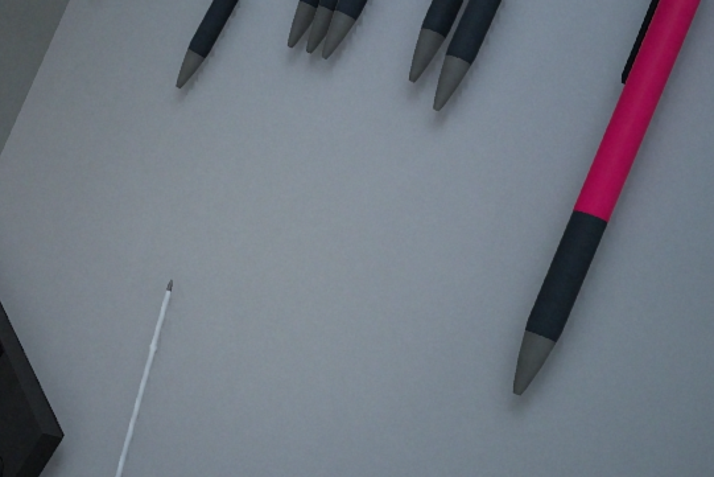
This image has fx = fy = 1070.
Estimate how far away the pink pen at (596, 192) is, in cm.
28.2
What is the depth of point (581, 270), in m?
0.294
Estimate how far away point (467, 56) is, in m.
0.350
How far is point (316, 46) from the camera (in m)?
0.417
